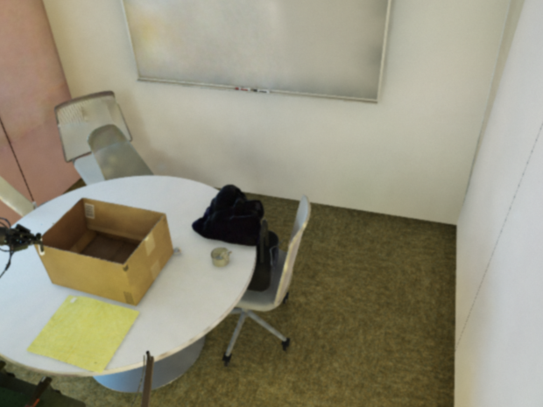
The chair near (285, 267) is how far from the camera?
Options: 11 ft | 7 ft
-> 7 ft
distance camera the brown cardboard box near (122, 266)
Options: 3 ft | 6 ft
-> 6 ft
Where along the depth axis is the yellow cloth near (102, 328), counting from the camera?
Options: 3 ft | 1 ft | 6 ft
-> 6 ft
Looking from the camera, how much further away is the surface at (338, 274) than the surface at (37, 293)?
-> 3 ft
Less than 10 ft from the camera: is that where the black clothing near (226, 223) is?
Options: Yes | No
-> Yes
